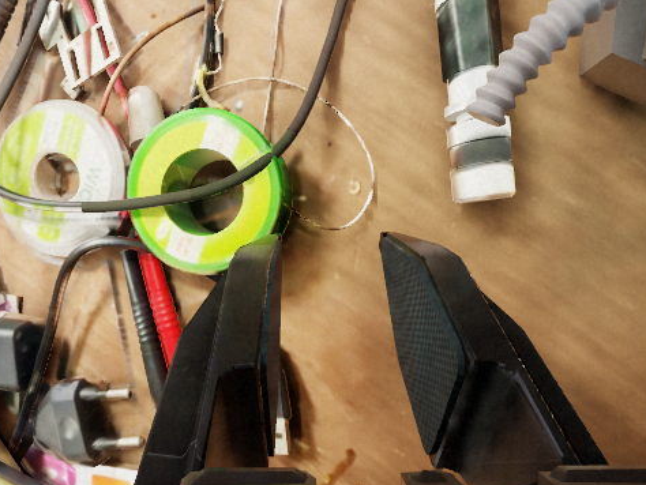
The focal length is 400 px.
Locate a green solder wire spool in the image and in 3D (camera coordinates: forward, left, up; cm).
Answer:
[176, 228], at (12.1, 4.5, 0.4)

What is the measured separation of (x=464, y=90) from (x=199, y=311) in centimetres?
9.5

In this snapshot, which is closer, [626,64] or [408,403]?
[626,64]

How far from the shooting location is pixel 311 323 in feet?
0.459

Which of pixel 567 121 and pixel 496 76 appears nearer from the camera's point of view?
pixel 496 76

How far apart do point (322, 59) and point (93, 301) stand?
4.67 inches

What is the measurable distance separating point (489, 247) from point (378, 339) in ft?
0.154

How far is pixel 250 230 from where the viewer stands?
4.69 inches

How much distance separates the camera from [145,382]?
0.146m

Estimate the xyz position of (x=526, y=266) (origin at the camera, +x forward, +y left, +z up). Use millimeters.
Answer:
(134, -63, -8)

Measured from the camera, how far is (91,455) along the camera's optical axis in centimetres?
13.4

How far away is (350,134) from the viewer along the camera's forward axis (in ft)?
0.447

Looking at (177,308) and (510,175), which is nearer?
(510,175)

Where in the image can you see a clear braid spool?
[67, 127]

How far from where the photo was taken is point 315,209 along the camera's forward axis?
0.138 meters

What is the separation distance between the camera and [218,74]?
0.138 metres

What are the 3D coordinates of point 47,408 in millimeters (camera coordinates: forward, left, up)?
(134, 99, -59)

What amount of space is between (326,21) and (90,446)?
16.6 cm

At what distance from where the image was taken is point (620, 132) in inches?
5.14
